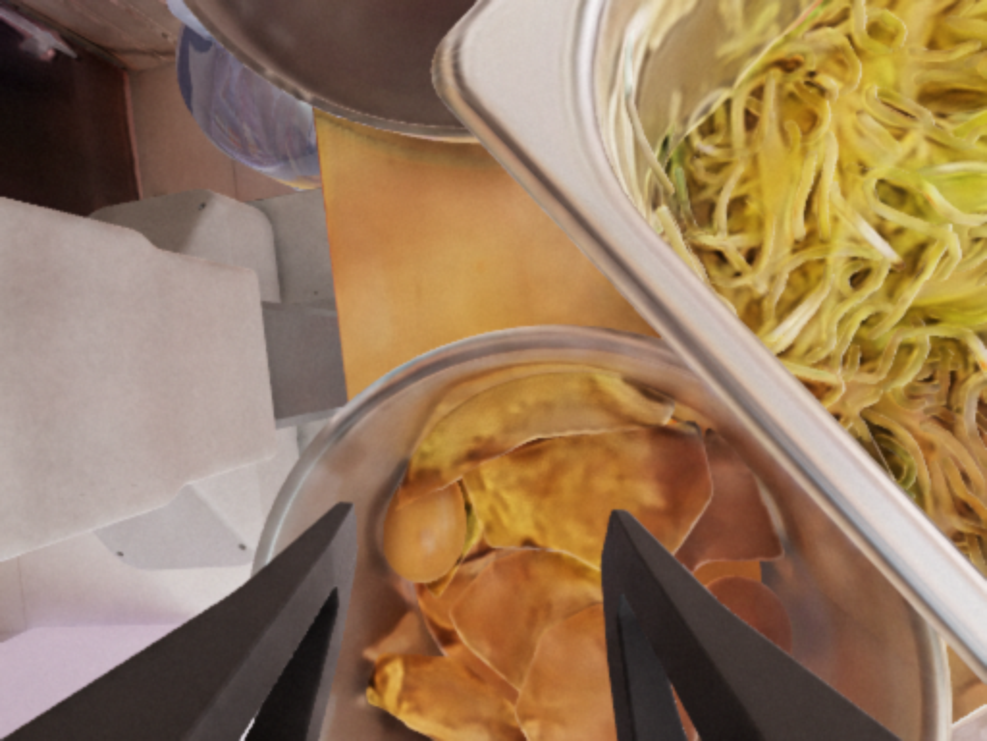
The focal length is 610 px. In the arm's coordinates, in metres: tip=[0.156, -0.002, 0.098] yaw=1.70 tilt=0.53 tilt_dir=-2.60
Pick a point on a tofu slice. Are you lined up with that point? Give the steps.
Tofu slice: pixel (631, 406)
Spot straight below the gripper: (556, 436)
Gap right in the picture ~ 0.028 m
Gap up in the picture ~ 0.015 m
Picture right, in the arm's axes = (cos(yaw), sin(yaw)) = (cos(1.70), sin(1.70)) = (-0.129, 0.992)
Picture up, in the arm's axes = (-sin(yaw), cos(yaw)) = (-0.992, -0.129)
Move = gap right * picture right + gap up * picture up = 0.028 * (-0.129, 0.992) + 0.015 * (-0.992, -0.129) = (-0.018, 0.026) m
Target = tip + move = (0.156, -0.002) + (-0.018, 0.026) = (0.138, 0.024) m
Distance to move = sqrt((-0.018)**2 + 0.026**2) = 0.032 m
Lined up (within 0.02 m)? 0.032 >= 0.02, so no
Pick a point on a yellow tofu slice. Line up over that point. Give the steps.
Yellow tofu slice: pixel (513, 491)
Spot straight below the gripper: (556, 436)
Gap right in the picture ~ -0.015 m
Gap up in the picture ~ -0.023 m
Picture right, in the arm's axes = (cos(yaw), sin(yaw)) = (cos(1.70), sin(1.70)) = (-0.129, 0.992)
Picture up, in the arm's axes = (-sin(yaw), cos(yaw)) = (-0.992, -0.129)
Move = gap right * picture right + gap up * picture up = -0.015 * (-0.129, 0.992) + (-0.023) * (-0.992, -0.129) = (0.025, -0.012) m
Target = tip + move = (0.156, -0.002) + (0.025, -0.012) = (0.181, -0.014) m
Distance to move = sqrt(0.025**2 + (-0.012)**2) = 0.028 m
Lined up before moving (within 0.02 m)? 0.028 >= 0.02, so no
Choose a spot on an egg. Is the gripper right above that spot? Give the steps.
Egg: pixel (409, 531)
Spot straight below the gripper: (556, 436)
Gap right in the picture ~ -0.057 m
Gap up in the picture ~ -0.045 m
Picture right, in the arm's axes = (cos(yaw), sin(yaw)) = (cos(1.70), sin(1.70)) = (-0.129, 0.992)
Picture up, in the arm's axes = (-sin(yaw), cos(yaw)) = (-0.992, -0.129)
Move = gap right * picture right + gap up * picture up = -0.057 * (-0.129, 0.992) + (-0.045) * (-0.992, -0.129) = (0.052, -0.051) m
Target = tip + move = (0.156, -0.002) + (0.052, -0.051) = (0.208, -0.053) m
Distance to move = sqrt(0.052**2 + (-0.051)**2) = 0.073 m
Lined up (within 0.02 m)? 0.073 >= 0.02, so no
